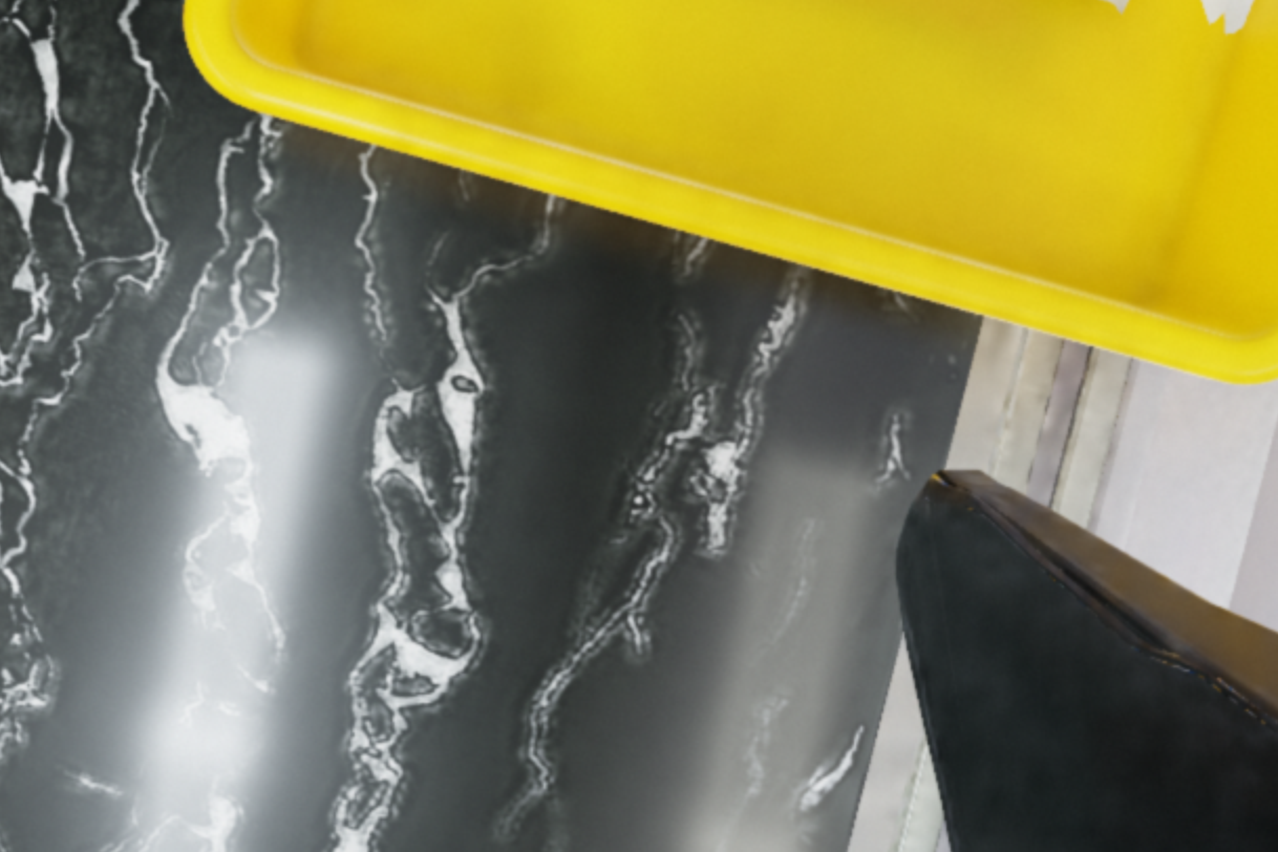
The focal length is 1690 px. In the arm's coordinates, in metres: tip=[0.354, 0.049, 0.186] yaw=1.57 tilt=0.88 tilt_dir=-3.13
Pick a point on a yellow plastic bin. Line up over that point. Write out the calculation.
Yellow plastic bin: pixel (441, 1)
Spot straight below the gripper: (460, 343)
Offset right in the picture: about -0.006 m
Offset up in the picture: about 0.082 m
Picture right, in the arm's axes = (cos(yaw), sin(yaw)) = (cos(1.57), sin(1.57)) = (0.001, 1.000)
Picture up, in the arm's axes = (-sin(yaw), cos(yaw)) = (-1.000, 0.001)
Move = offset right * picture right + offset up * picture up = -0.006 * (0.001, 1.000) + 0.082 * (-1.000, 0.001) = (-0.082, -0.006) m
Target = tip + move = (0.354, 0.049) + (-0.082, -0.006) = (0.272, 0.043) m
Length of the move = sqrt((-0.082)^2 + (-0.006)^2) = 0.082 m
Already lined up (within 0.02 m)? 0.082 >= 0.02, so no
